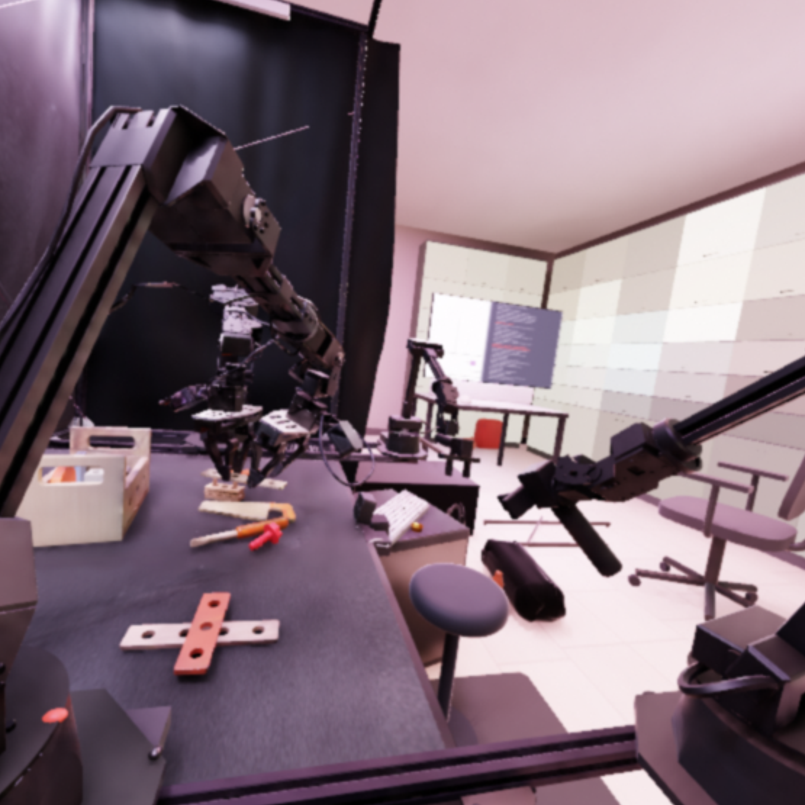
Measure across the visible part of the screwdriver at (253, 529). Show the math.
Physical span ~ 15.1 cm
Edges: (190, 544), (288, 521)
Span in the image = sqrt((288 - 190)**2 + (544 - 521)**2) = 101 px
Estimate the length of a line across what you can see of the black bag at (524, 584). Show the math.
Physical span ~ 47.2 cm
Edges: (487, 542), (555, 620)
Span in the image = sqrt((555 - 487)**2 + (620 - 542)**2) = 103 px
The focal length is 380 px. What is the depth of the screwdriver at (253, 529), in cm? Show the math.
Depth = focal length * physical span / span in the image = 380 * 15.1 / 101 = 56.8 cm
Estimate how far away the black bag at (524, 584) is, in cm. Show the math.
Depth = focal length * physical span / span in the image = 380 * 47.2 / 103 = 174.1 cm
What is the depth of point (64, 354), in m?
0.20
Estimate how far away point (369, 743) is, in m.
0.30
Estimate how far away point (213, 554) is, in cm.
54.7
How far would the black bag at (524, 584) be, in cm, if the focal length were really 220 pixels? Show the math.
Depth = focal length * physical span / span in the image = 220 * 47.2 / 103 = 100.8 cm
